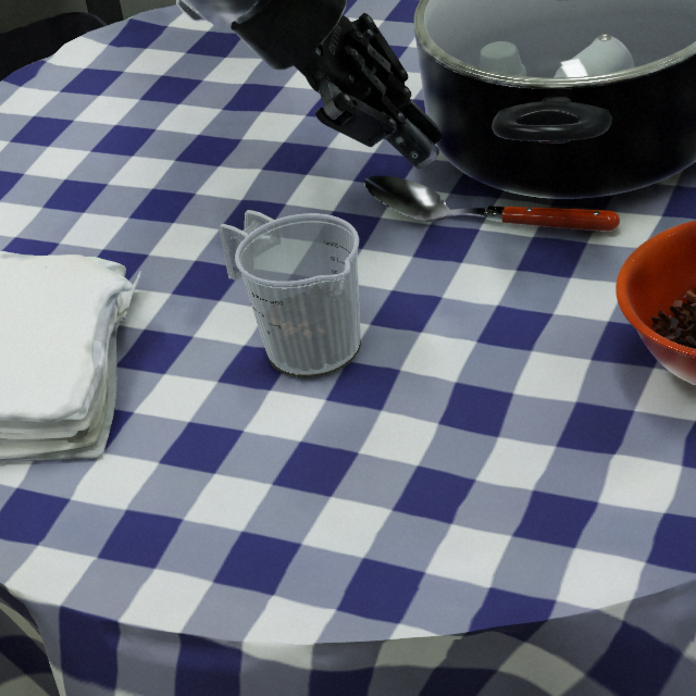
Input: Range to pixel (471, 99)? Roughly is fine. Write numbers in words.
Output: four feet
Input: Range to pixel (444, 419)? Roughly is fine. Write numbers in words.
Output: four feet
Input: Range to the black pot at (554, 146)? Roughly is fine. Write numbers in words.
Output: four feet
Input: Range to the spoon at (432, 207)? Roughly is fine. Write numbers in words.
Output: five feet
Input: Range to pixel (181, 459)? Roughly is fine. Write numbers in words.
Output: four feet
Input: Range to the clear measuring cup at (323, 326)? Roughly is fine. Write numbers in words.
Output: four feet
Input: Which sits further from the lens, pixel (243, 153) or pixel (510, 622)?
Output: pixel (243, 153)
